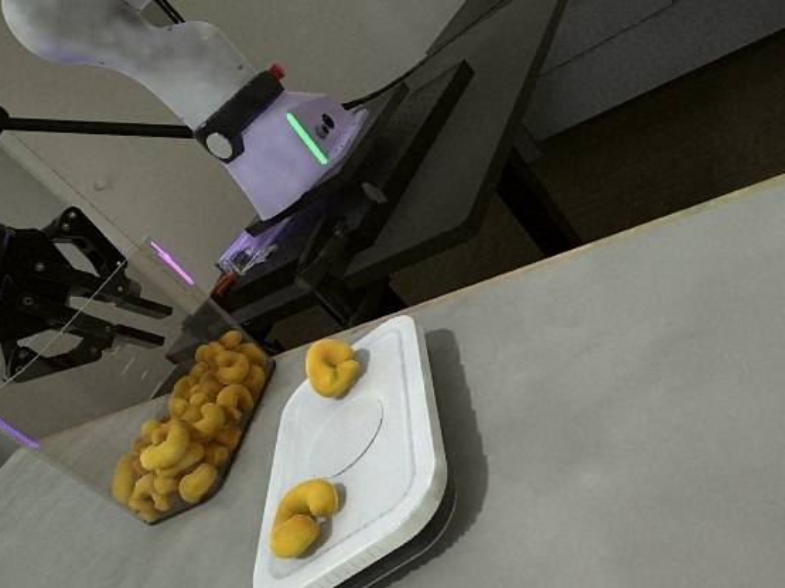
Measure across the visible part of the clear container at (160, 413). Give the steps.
Physical span ≈ 15.0 cm
Edges: (62, 329), (224, 482)
Span in the image = √((224 − 62)² + (482 − 329)²) = 223 px
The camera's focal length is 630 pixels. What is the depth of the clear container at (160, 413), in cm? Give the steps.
Depth = focal length × physical span ÷ span in the image = 630 × 15.0 ÷ 223 = 42.4 cm
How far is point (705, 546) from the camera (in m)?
0.199
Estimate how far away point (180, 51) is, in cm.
71.8
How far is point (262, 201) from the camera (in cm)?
80.3
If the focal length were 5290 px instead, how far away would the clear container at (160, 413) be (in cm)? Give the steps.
Depth = focal length × physical span ÷ span in the image = 5290 × 15.0 ÷ 223 = 355.8 cm
